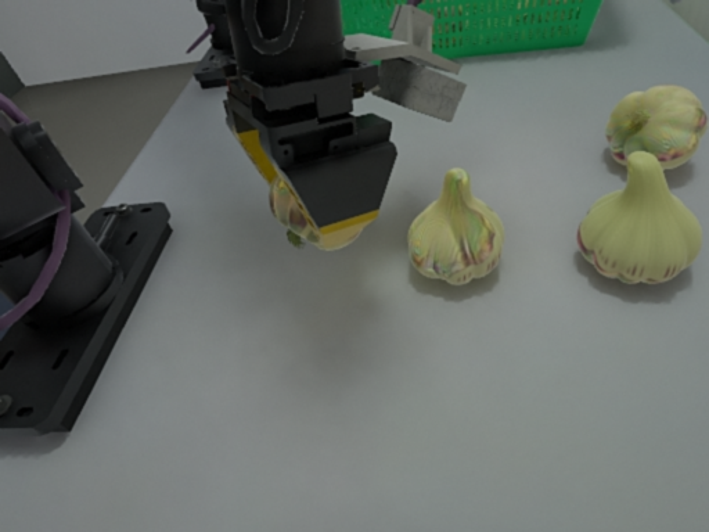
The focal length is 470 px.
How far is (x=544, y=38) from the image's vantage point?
51.3cm

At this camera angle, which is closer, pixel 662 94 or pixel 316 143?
pixel 316 143

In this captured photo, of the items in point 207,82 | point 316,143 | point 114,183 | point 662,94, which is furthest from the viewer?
point 114,183

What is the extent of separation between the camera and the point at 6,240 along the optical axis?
27.0cm

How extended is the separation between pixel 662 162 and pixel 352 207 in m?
0.24

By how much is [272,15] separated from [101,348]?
235mm

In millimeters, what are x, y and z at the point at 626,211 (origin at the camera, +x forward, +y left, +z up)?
(263, -153, 31)

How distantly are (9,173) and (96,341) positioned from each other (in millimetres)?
119

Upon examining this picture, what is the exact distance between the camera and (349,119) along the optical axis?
0.729 feet

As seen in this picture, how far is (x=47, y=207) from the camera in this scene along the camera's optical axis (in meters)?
0.25

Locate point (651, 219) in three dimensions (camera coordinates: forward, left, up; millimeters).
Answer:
(256, -163, 25)

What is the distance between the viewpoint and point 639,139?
329 millimetres

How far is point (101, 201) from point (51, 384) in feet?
5.99

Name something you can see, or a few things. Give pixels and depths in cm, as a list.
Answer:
- pale yellow garlic bulb [616,226]: 26.6 cm

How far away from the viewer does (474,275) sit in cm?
29.4

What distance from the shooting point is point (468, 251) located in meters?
0.28

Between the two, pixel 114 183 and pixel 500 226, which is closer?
pixel 500 226

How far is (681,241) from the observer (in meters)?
0.26
